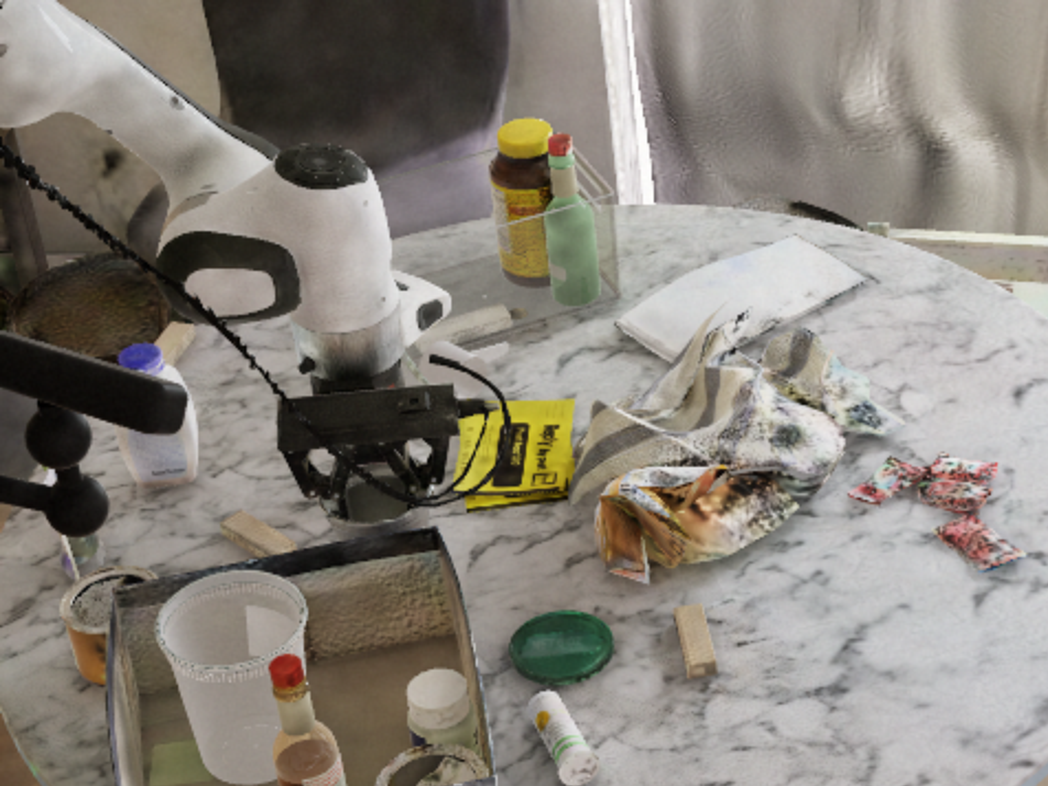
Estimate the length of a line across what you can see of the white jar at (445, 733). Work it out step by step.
Actual size ≈ 5.2 cm
Edge pixels: (409, 739), (477, 728)
Apparent size = √((477 - 409)² + (739 - 728)²) = 69 px
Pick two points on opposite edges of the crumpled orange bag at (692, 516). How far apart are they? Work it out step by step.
Actual size ≈ 8.6 cm
Edge pixels: (676, 466), (708, 561)
Apparent size = √((708 - 676)² + (561 - 466)²) = 100 px
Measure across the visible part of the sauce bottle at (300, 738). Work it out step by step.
Actual size ≈ 4.3 cm
Edge pixels: (273, 744), (331, 733)
Apparent size = √((331 - 273)² + (744 - 733)²) = 59 px
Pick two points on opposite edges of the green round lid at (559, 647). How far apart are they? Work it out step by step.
Actual size ≈ 8.8 cm
Edge pixels: (509, 647), (614, 647)
Apparent size = 614 - 509 = 105 px
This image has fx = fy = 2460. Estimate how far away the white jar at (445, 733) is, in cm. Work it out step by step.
Depth = focal length × actual size / apparent size = 2460 × 5.2 / 69 = 185.4 cm
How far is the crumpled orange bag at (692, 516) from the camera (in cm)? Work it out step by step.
Depth = focal length × actual size / apparent size = 2460 × 8.6 / 100 = 211.6 cm
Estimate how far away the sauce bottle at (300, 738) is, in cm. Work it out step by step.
Depth = focal length × actual size / apparent size = 2460 × 4.3 / 59 = 179.3 cm
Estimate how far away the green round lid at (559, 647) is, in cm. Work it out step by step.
Depth = focal length × actual size / apparent size = 2460 × 8.8 / 105 = 206.2 cm
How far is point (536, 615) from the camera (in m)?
2.090
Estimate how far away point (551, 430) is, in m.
2.305
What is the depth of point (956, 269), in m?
2.492
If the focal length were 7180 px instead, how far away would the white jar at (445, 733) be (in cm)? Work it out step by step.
Depth = focal length × actual size / apparent size = 7180 × 5.2 / 69 = 541.1 cm
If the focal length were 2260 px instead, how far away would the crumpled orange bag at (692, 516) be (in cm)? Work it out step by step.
Depth = focal length × actual size / apparent size = 2260 × 8.6 / 100 = 194.4 cm
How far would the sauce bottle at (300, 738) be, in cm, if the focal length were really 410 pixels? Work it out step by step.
Depth = focal length × actual size / apparent size = 410 × 4.3 / 59 = 29.9 cm
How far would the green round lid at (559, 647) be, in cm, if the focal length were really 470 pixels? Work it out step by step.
Depth = focal length × actual size / apparent size = 470 × 8.8 / 105 = 39.4 cm
